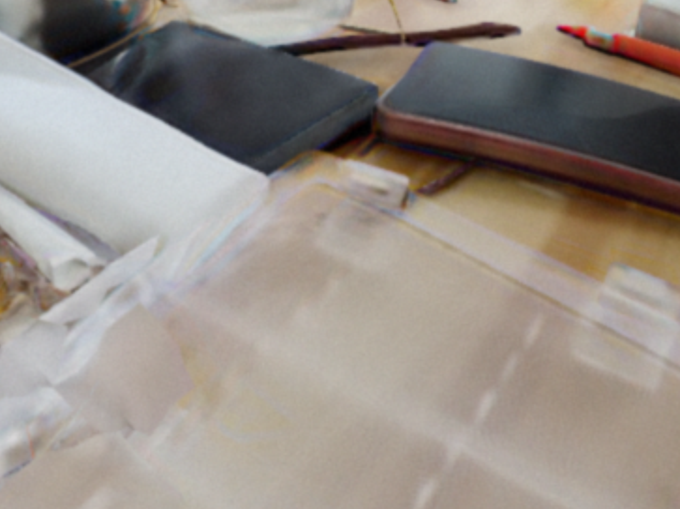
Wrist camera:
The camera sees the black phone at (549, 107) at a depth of 9 inches.
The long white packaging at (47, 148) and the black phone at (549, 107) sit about 7 inches from each other.
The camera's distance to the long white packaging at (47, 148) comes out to 8 inches.
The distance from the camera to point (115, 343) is 5 inches.
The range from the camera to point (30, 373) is 5 inches.
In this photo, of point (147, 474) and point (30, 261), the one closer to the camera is point (147, 474).
